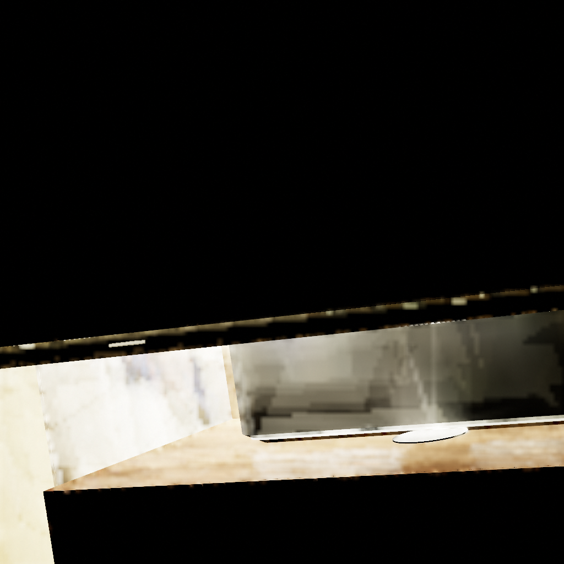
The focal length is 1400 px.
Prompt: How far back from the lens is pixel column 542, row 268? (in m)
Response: 1.72m

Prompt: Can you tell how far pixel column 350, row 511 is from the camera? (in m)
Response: 1.88m

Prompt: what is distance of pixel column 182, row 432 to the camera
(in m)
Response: 2.71m

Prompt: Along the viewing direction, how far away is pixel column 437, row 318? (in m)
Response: 1.79m

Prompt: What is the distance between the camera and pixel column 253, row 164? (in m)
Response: 1.90m

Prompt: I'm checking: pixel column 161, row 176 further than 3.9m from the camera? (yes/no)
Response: no

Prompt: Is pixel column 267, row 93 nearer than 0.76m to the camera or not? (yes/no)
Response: no

